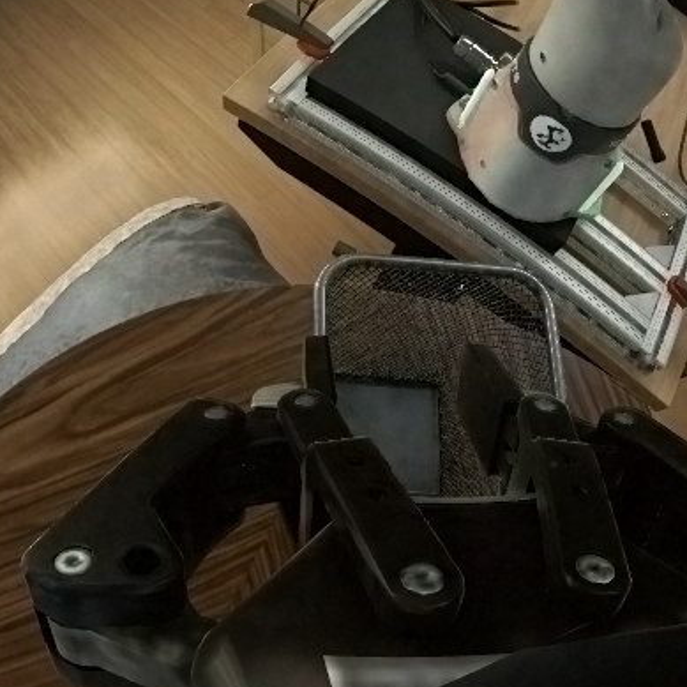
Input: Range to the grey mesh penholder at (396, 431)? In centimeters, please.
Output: 32 centimeters
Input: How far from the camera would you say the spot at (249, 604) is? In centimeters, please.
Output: 7 centimeters
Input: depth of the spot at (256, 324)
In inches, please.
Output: 13 inches
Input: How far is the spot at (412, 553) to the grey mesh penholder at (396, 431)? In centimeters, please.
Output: 24 centimeters
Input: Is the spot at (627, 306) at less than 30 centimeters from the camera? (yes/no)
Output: no
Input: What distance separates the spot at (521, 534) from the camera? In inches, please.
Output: 4 inches
